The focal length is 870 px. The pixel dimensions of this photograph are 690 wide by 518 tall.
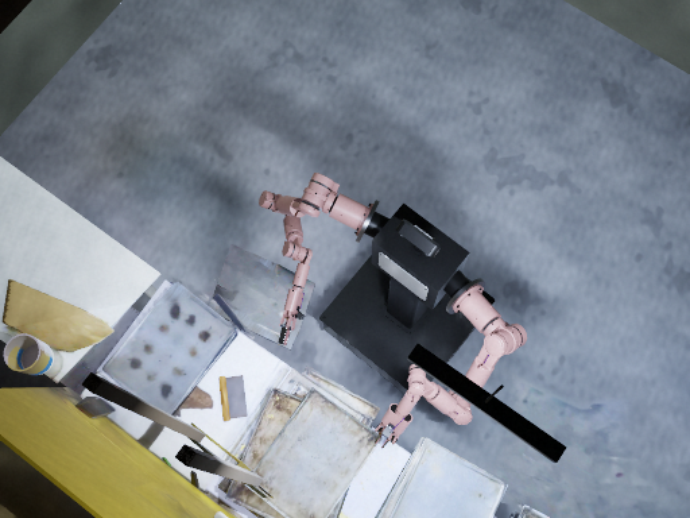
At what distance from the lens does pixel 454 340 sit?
3.833m

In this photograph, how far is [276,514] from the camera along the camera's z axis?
308.6cm

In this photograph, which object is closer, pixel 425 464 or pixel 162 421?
pixel 162 421

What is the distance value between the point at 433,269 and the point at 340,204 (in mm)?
407

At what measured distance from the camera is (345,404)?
3212mm

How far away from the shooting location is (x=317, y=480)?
3.107 meters

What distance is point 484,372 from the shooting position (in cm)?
293.8

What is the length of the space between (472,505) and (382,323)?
3.320 ft

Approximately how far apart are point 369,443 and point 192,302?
0.876 meters

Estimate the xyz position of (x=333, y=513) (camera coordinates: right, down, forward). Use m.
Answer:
(-0.041, 0.913, 3.112)

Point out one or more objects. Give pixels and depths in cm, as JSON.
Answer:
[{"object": "flat tan sheet", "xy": [31, 320], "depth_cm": 337.8}, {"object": "stained baking tray", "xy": [275, 421], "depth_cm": 318.1}]

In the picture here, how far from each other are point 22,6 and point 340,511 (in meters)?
2.005

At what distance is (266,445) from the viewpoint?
315.8 centimetres

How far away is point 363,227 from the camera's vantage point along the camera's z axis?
9.980ft

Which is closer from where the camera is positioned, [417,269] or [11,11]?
[11,11]

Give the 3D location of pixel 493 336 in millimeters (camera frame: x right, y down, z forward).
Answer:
(498, 259, 2895)

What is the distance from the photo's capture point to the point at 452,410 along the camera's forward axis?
9.737 feet

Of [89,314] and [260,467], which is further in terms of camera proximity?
[89,314]
